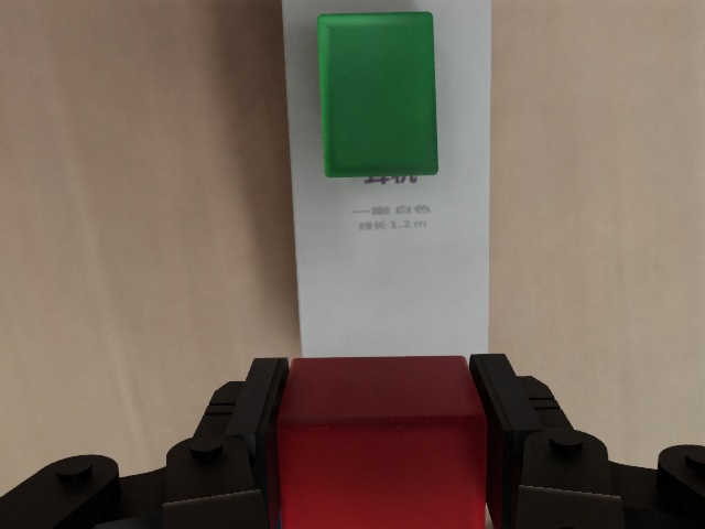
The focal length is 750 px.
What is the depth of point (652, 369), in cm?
36.4
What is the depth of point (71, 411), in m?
0.373
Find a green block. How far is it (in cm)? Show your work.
Location: (392, 108)
Edge pixels: (374, 12), (380, 176)
Apparent size = √((380 − 374)² + (176 − 12)²) = 164 px
Real size ≈ 3.8 cm
Distance = focal length × real size / apparent size = 750 × 3.8 / 164 = 17.4 cm
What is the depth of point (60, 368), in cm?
36.7
